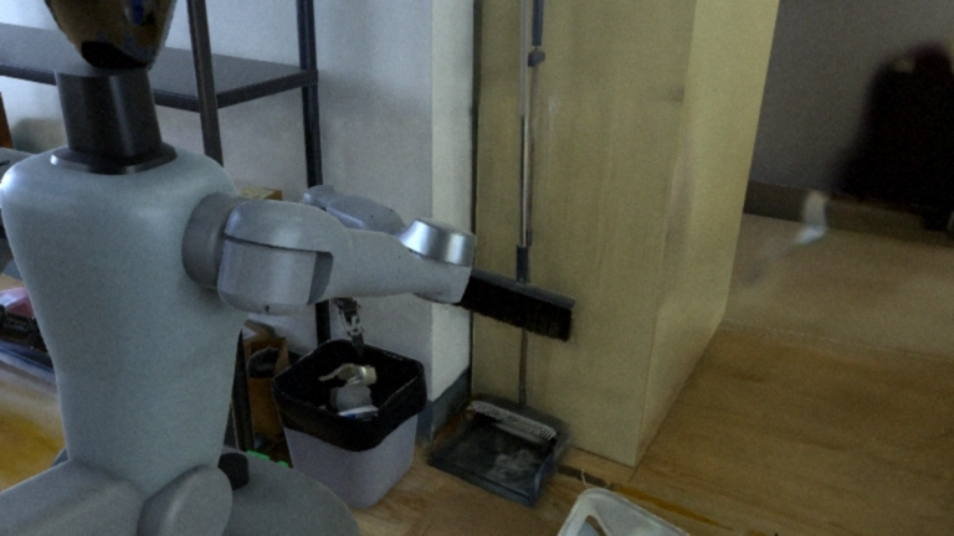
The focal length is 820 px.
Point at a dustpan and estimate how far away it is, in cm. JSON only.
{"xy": [517, 467], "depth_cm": 175.0}
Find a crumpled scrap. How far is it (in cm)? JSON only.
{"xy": [348, 401], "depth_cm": 165.1}
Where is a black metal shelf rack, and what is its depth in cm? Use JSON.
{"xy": [184, 89], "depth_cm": 139.0}
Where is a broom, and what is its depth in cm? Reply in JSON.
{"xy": [553, 309], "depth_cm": 163.1}
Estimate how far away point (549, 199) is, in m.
1.618
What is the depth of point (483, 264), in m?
1.760
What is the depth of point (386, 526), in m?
1.589
